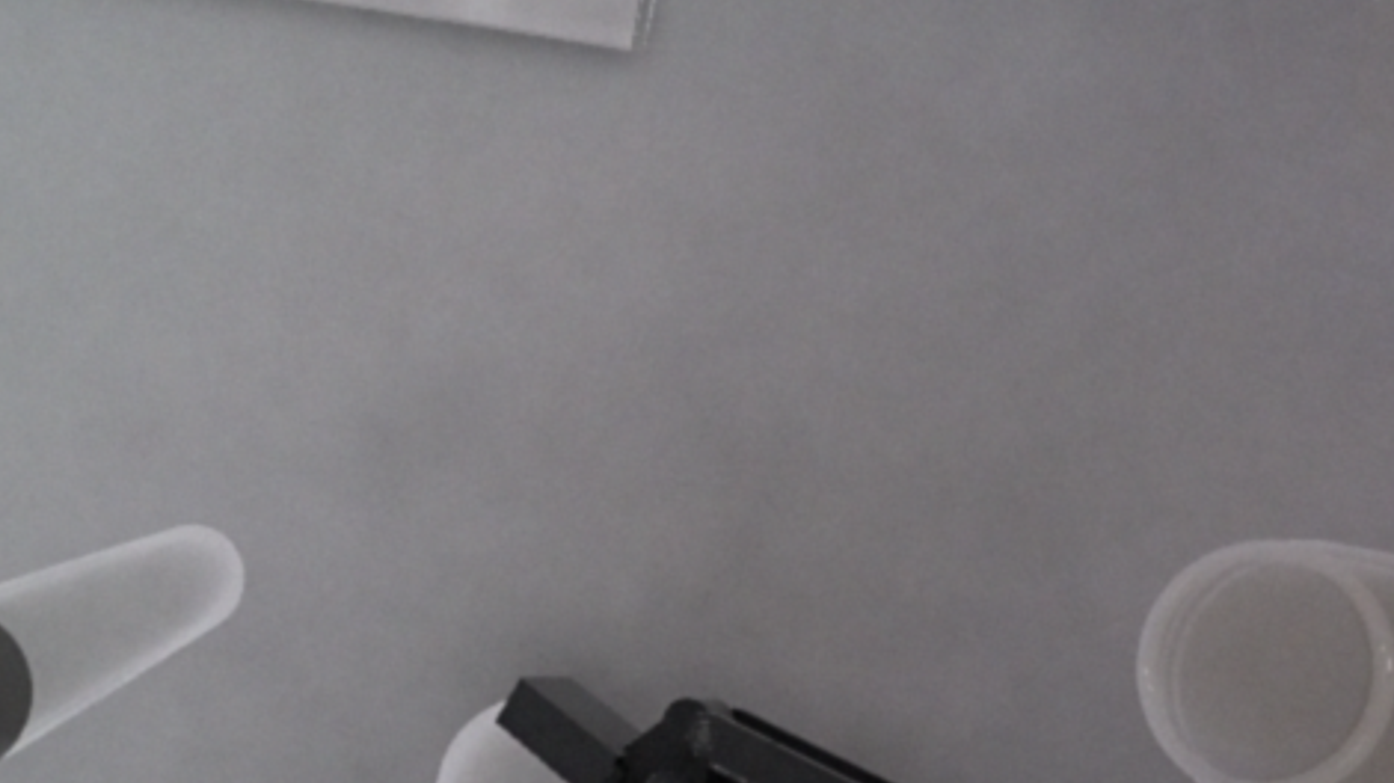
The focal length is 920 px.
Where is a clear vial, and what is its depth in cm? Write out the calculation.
Pixel: (179, 570)
Opposite edges: (80, 557), (133, 679)
Apparent size = √((133 - 80)² + (679 - 557)²) = 133 px
Actual size ≈ 2.0 cm
Depth = focal length · actual size / apparent size = 920 · 2.0 / 133 = 13.8 cm
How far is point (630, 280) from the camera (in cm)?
18.0
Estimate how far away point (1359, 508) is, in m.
0.18
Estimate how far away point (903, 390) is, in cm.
18.0
